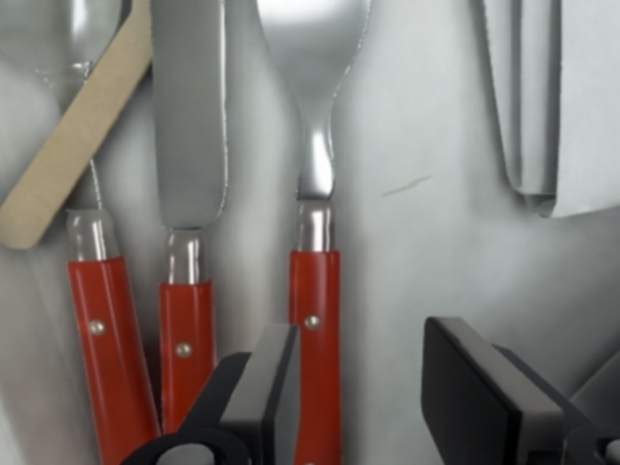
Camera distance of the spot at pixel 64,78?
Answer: 11.9 cm.
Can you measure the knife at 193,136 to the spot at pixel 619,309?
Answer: 13.5 cm.
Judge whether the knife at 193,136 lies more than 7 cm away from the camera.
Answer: Yep.
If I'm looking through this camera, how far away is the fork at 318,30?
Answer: 11.8 cm.
